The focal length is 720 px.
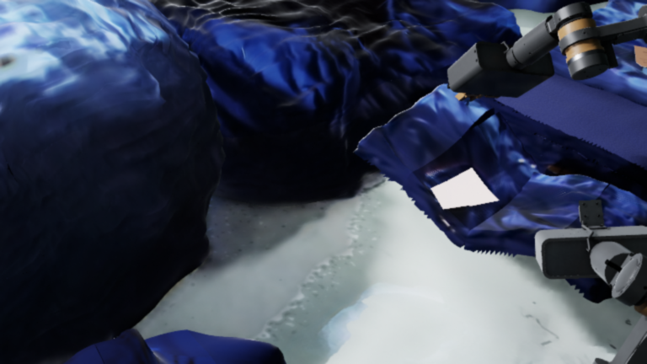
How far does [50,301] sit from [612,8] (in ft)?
4.915

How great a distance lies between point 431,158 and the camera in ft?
3.848

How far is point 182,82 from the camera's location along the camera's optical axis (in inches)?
47.34

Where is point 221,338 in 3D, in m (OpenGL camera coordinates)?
(-0.137, -0.211, -0.975)

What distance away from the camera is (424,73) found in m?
1.642

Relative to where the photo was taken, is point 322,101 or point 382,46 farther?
point 382,46

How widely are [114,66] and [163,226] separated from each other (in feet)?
0.840

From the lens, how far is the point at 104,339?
1.073m

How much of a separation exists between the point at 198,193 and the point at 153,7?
1.162 feet

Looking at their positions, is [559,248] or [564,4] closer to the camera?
[559,248]

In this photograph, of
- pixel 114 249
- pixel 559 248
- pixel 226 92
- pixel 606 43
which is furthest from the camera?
pixel 226 92

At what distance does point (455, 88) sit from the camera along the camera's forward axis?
1.161 m

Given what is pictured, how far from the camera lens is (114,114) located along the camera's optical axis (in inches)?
43.06

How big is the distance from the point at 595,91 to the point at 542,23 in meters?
0.606

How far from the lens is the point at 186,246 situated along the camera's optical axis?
119.8 cm

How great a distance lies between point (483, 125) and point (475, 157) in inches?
2.34

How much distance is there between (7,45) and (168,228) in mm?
363

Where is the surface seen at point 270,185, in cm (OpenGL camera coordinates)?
(-10.1, -0.7, -138.3)

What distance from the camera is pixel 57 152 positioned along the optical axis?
1.009 meters

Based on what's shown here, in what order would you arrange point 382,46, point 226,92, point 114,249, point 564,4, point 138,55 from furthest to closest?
point 564,4 > point 382,46 > point 226,92 > point 138,55 > point 114,249

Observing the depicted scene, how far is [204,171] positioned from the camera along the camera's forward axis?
49.33 inches

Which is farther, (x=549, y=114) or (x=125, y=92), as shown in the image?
(x=549, y=114)

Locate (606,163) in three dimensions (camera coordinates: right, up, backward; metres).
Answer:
(0.536, 0.034, -1.372)
